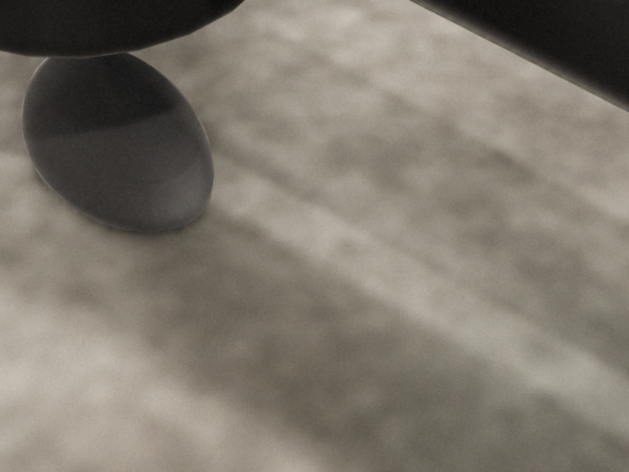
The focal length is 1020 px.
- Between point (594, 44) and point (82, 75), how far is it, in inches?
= 6.5
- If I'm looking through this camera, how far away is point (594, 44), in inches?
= 5.7
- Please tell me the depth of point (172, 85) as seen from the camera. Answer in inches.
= 11.0
